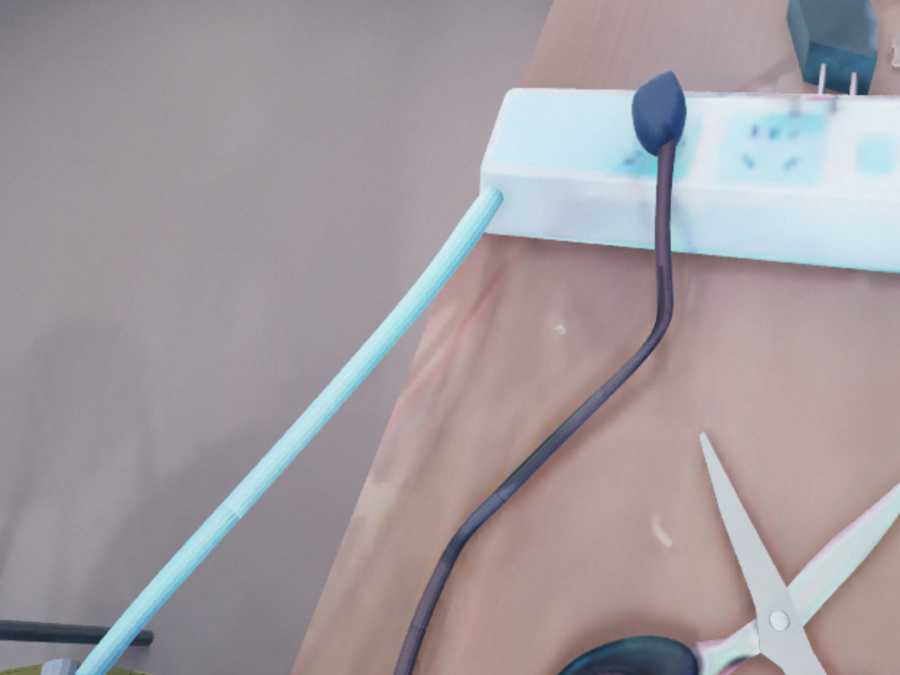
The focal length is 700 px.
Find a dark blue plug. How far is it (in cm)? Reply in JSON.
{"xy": [662, 107], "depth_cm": 24.1}
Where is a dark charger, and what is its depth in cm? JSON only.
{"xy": [845, 43], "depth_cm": 27.7}
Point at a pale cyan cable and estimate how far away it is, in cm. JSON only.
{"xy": [361, 368], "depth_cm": 19.6}
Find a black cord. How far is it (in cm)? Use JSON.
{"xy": [531, 463], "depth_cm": 23.3}
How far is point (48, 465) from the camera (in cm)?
125.3
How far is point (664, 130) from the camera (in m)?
0.24
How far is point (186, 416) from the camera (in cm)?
123.4
